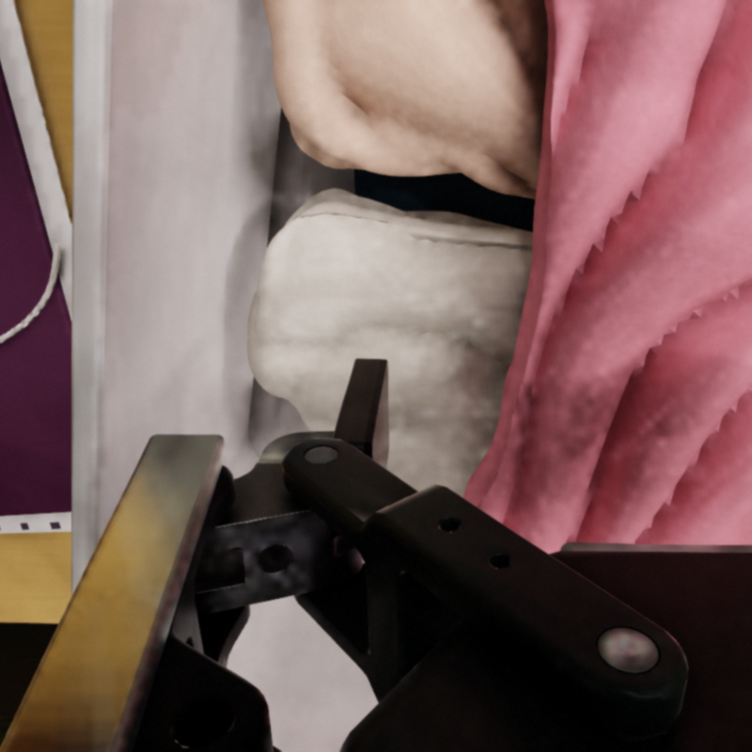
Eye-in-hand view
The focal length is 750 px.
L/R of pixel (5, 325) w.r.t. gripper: left
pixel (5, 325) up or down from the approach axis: down
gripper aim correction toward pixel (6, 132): left: 19.1 cm and up: 4.0 cm
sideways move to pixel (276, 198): left: 9.6 cm
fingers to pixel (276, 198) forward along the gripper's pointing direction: 13.3 cm
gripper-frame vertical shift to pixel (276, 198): up: 1.5 cm
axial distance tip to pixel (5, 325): 12.8 cm
